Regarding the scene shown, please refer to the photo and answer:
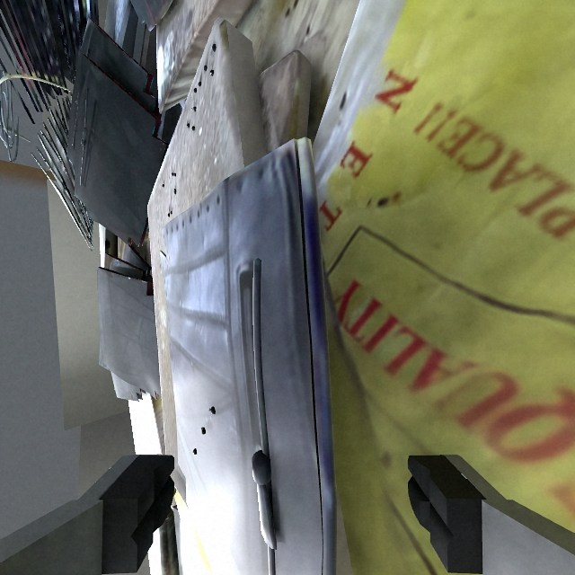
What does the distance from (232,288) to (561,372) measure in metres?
0.11

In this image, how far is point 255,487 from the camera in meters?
0.07

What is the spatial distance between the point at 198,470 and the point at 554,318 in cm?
18.1

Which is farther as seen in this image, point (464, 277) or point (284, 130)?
point (284, 130)

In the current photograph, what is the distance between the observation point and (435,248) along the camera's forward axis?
0.08 m

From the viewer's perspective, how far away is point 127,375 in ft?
1.30

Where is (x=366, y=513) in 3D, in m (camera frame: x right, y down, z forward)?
(0.039, 0.112, 0.109)

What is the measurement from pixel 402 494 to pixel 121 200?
45.8 cm

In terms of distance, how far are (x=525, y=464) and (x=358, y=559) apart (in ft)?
0.32

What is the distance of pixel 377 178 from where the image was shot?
10.1cm

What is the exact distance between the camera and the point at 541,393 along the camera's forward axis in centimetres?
7.1

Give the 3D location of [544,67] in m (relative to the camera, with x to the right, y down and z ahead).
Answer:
(0.075, -0.064, 0.064)

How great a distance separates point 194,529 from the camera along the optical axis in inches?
10.91

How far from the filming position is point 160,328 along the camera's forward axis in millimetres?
271

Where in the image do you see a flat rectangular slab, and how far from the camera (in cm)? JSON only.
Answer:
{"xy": [278, 96], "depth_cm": 13.1}

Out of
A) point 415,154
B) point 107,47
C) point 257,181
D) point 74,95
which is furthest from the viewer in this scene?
point 74,95

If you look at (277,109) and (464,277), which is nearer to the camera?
(464,277)

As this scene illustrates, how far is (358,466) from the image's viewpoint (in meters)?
0.11
